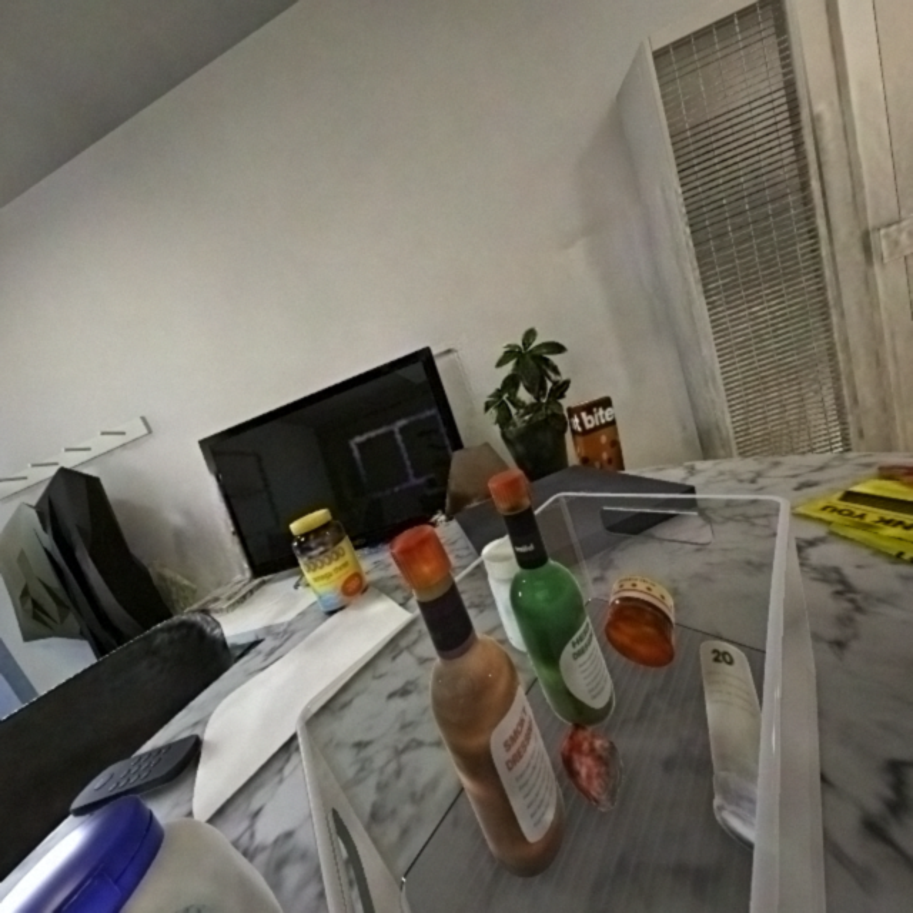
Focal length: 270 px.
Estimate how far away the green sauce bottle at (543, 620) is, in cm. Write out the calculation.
Actual size ≈ 4.6 cm
Edges: (519, 629), (584, 607)
Apparent size = √((584 - 519)² + (629 - 607)²) = 69 px
Distance = focal length · actual size / apparent size = 270 · 4.6 / 69 = 18.0 cm
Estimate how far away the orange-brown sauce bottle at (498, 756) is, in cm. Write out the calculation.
Actual size ≈ 15.6 cm
Edges: (433, 583), (542, 872)
Apparent size = √((542 - 433)² + (872 - 583)²) = 309 px
Distance = focal length · actual size / apparent size = 270 · 15.6 / 309 = 13.6 cm
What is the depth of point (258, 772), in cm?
24.1
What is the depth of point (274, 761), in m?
0.246
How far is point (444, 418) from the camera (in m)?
0.904
